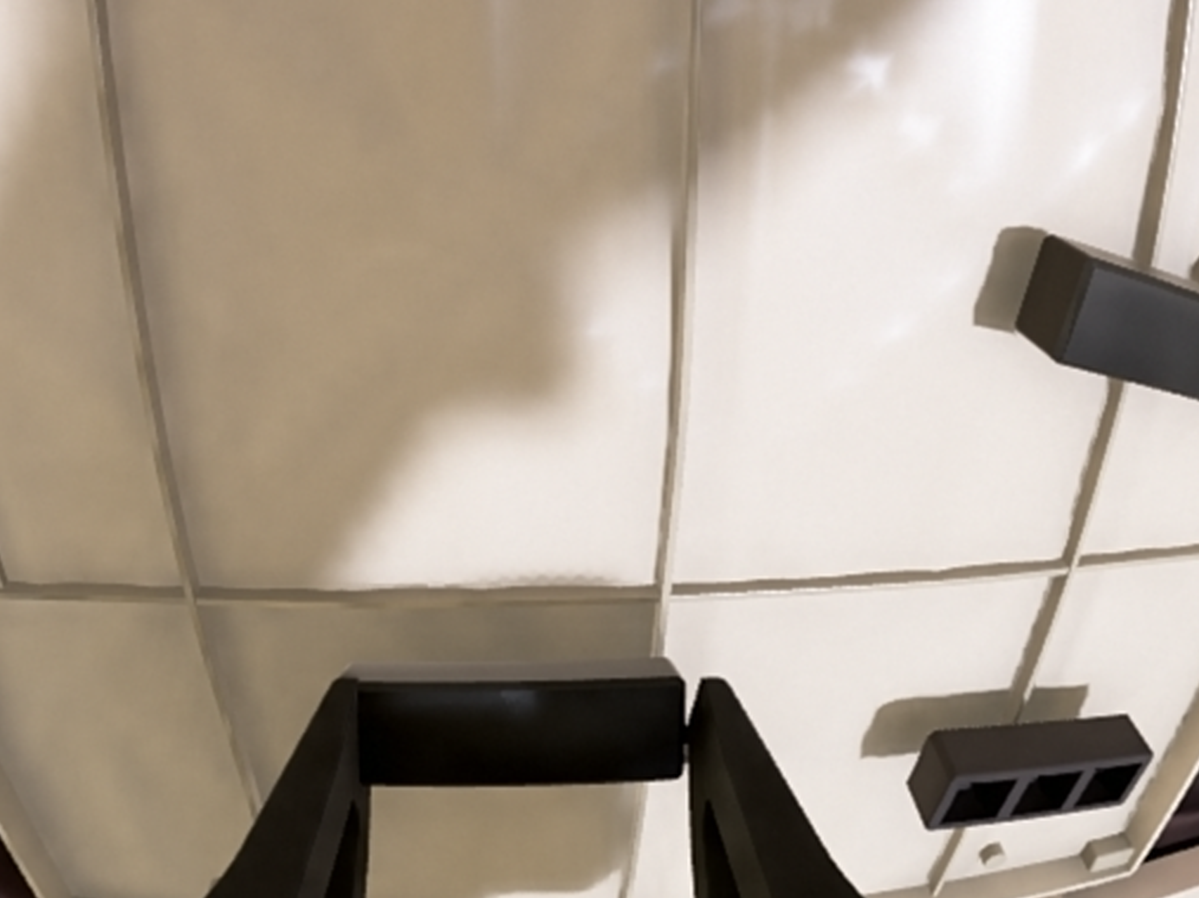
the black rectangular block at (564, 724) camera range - 4.3 in
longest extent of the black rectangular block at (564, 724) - 1.6 in
